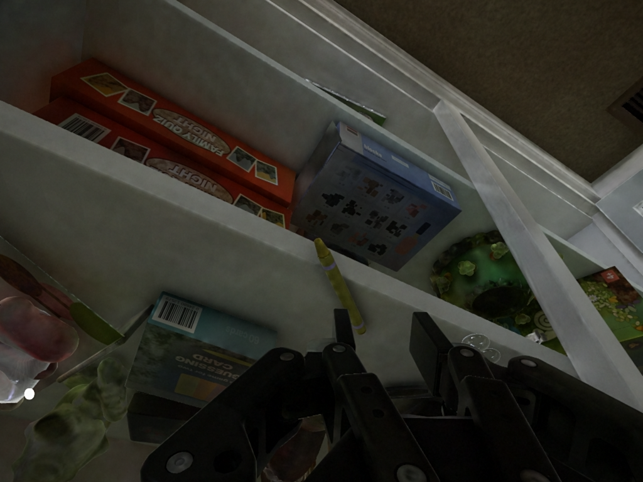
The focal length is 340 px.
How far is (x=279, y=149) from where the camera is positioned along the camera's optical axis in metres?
0.469

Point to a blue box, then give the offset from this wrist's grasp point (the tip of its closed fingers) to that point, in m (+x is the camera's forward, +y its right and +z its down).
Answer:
(348, 207), offset (0.284, 0.007, -0.088)

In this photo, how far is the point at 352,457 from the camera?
80 millimetres

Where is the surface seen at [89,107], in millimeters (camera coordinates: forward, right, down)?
(362, -245, -141)

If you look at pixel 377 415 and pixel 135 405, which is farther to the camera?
pixel 135 405

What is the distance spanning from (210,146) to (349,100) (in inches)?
15.16

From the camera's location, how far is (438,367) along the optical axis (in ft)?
0.434

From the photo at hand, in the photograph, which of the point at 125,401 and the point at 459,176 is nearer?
the point at 125,401

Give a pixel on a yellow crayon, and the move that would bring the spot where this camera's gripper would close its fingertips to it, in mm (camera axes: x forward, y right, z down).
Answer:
(330, 268), offset (31, -23, -27)

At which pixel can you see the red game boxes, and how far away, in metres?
(189, 142), 0.398 metres

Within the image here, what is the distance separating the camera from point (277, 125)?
1.469ft

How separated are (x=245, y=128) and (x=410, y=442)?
439 mm

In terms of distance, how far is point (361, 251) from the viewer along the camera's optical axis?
50.6 cm

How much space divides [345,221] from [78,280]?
31.4 cm

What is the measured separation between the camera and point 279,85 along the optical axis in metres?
0.414

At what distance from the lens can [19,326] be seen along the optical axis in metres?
0.197

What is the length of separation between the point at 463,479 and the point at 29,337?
0.771 feet

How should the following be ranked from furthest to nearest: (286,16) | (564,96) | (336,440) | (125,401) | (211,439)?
(564,96)
(286,16)
(125,401)
(336,440)
(211,439)

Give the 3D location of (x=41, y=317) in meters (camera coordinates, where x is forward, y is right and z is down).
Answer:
(0.206, -0.168, 0.046)

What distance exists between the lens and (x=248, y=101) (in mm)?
428
